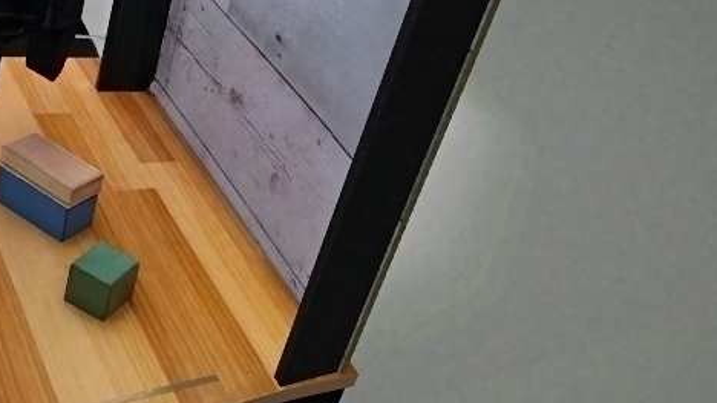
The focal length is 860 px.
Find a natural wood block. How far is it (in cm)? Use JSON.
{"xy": [20, 155], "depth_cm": 54.6}
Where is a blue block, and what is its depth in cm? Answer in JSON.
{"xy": [6, 192], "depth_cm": 56.1}
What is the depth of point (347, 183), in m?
0.444
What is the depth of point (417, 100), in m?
0.427
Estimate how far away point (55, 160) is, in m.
0.554
